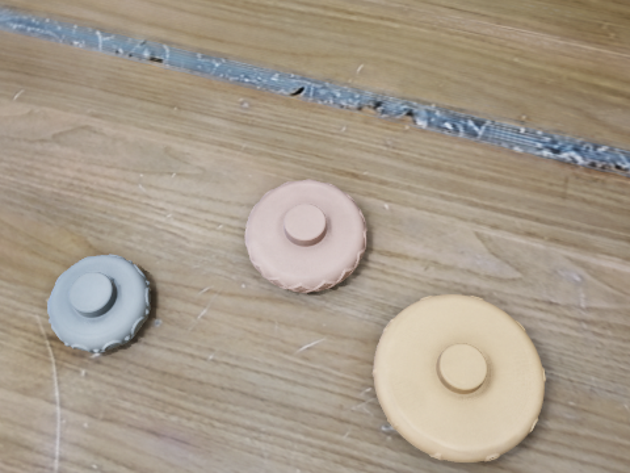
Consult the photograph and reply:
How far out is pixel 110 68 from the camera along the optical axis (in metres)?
0.474

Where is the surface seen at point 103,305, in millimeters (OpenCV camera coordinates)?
(-122, 40, 360)

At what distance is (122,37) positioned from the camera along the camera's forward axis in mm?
488

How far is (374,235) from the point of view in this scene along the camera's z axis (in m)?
0.407

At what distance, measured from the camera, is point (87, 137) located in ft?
1.462

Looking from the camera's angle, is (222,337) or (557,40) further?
(557,40)

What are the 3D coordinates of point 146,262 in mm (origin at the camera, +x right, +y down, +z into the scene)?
(-108, 16, 401)

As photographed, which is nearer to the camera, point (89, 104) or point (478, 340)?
point (478, 340)

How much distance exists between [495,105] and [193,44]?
0.230m

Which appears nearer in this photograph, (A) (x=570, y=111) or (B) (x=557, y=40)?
(A) (x=570, y=111)

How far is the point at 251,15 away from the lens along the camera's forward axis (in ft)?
1.626

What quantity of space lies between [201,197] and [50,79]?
0.160 meters

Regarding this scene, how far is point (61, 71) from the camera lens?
473 millimetres

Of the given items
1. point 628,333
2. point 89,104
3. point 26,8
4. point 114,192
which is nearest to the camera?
point 628,333

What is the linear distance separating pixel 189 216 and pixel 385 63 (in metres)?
0.185

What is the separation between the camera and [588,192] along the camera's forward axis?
0.419 metres

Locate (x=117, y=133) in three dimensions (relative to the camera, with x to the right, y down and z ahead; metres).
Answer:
(-0.140, -0.073, 0.447)

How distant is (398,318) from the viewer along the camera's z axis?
1.198 feet

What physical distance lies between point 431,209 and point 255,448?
18.5 centimetres

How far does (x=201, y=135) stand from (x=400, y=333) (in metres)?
0.199

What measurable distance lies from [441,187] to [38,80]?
0.307 m

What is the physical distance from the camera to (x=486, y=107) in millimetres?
451

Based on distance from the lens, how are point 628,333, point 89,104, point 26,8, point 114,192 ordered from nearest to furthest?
1. point 628,333
2. point 114,192
3. point 89,104
4. point 26,8
